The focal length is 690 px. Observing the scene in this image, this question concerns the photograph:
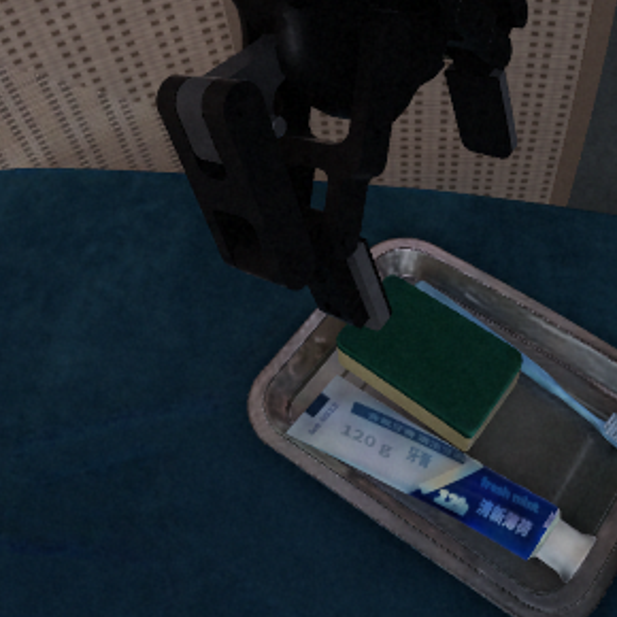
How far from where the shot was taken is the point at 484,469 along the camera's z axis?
387 mm

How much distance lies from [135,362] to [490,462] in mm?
253

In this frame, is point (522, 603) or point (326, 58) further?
point (522, 603)

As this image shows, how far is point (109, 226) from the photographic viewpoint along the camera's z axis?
55.4 centimetres

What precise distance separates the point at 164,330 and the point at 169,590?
0.188 metres

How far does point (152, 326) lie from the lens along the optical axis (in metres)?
0.494

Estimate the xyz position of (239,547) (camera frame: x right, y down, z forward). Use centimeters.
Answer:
(-4.1, 14.5, 40.0)

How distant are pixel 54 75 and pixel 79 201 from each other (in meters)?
0.385

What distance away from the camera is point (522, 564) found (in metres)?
0.378

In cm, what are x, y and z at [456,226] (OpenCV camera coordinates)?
(11.3, -6.3, 51.9)

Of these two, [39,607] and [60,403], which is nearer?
[39,607]

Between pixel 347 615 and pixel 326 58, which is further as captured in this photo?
pixel 347 615

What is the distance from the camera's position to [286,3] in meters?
0.150

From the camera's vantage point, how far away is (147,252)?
0.534 metres

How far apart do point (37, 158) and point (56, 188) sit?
16.53 inches

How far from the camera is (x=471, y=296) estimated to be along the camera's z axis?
47.4cm

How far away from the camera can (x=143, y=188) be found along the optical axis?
1.881 ft
